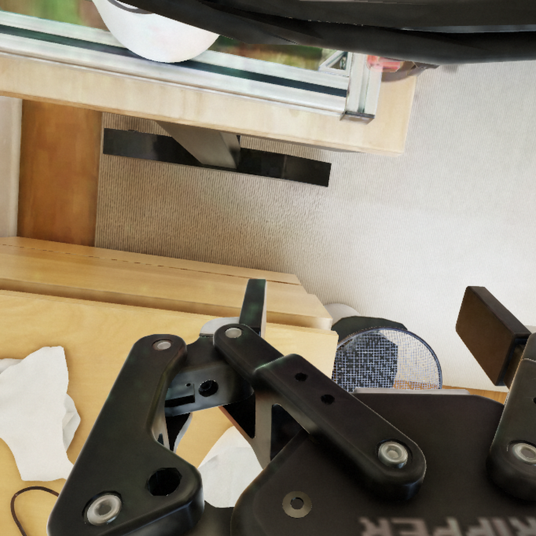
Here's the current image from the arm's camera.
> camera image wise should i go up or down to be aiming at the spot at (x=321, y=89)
up
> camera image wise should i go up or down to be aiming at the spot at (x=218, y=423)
down
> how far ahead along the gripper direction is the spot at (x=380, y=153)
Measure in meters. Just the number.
0.426
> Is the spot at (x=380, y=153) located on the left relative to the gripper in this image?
no
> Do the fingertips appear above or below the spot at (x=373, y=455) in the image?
above
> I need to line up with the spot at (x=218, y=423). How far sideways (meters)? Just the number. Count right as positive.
-0.128
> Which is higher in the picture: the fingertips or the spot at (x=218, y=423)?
the fingertips
